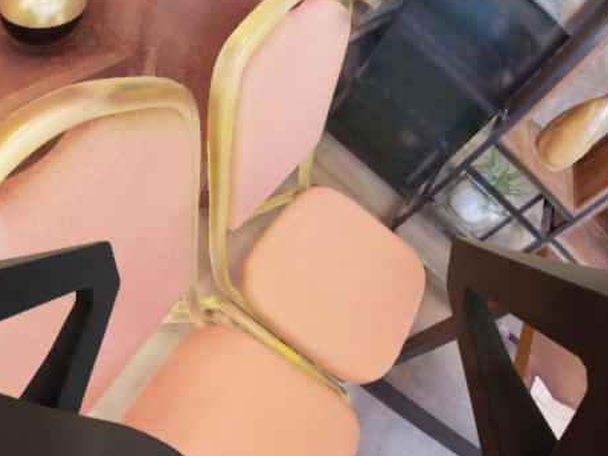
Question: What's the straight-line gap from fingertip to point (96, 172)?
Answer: 30 centimeters

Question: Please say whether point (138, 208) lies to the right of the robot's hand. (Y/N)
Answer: N

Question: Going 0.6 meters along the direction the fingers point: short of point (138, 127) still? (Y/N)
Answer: N

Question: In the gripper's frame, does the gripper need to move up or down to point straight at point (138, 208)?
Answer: Down

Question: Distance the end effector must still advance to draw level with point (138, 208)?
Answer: 28 centimeters

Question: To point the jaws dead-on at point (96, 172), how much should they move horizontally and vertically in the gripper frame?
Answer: Left by 19 centimeters, down by 6 centimeters

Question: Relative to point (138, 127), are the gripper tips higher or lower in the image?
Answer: Lower

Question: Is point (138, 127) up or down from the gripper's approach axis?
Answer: Down

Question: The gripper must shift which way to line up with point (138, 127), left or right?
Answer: Left

